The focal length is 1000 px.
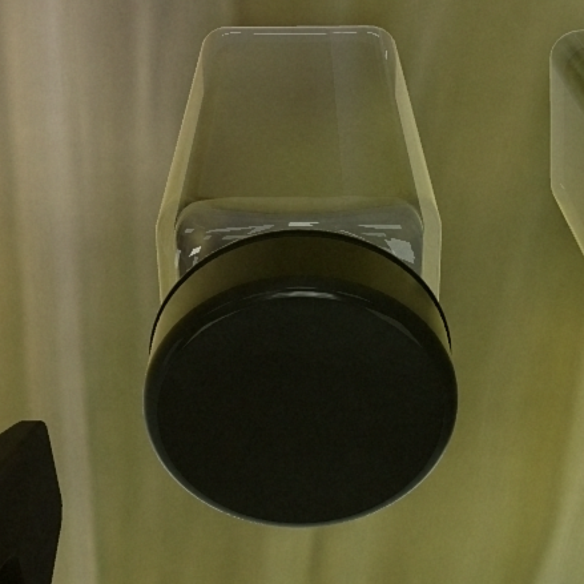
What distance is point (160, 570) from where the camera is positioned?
0.303 m

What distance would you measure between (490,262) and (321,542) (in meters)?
0.104

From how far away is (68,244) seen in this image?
24.3 cm

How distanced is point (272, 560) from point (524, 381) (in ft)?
0.311

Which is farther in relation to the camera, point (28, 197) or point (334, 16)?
point (28, 197)

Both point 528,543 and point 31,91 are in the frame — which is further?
point 528,543

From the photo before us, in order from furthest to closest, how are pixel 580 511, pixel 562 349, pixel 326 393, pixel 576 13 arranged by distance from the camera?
pixel 580 511
pixel 562 349
pixel 576 13
pixel 326 393

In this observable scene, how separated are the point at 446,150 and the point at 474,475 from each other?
0.332 ft

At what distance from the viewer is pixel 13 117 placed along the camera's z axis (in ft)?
0.739

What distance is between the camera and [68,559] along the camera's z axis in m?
0.300

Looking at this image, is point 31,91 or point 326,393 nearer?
point 326,393

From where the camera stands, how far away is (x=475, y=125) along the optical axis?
0.225 metres

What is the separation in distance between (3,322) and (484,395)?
0.414 feet

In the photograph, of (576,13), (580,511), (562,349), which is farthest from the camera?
(580,511)

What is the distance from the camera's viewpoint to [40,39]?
21.5 centimetres

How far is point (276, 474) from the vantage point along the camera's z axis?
139 millimetres

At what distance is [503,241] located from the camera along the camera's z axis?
0.241 metres

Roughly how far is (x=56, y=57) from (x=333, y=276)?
119mm

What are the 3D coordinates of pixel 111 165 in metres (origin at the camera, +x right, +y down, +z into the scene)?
(-0.042, -0.029, 0.231)

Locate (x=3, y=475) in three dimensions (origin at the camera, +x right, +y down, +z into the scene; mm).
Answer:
(-27, 17, 98)

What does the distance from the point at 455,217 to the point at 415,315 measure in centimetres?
11.5

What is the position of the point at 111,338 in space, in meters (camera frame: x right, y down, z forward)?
(-0.046, 0.012, 0.257)

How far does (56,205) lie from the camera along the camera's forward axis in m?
0.237
